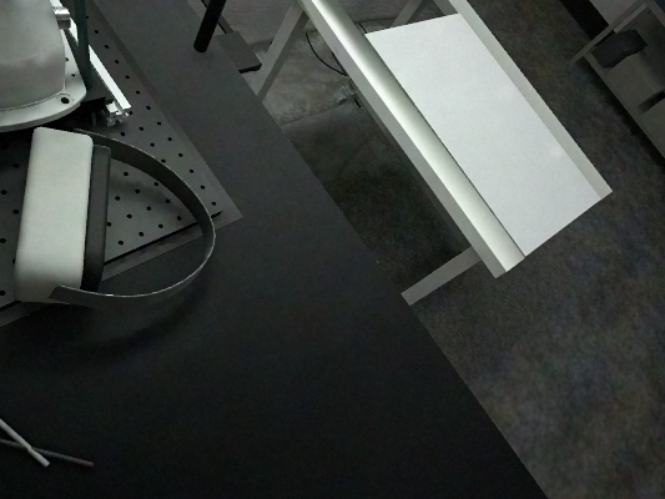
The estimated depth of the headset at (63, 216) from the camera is 21 inches.
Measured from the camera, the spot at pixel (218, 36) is 35 inches away.
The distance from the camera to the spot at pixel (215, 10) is 30 inches.
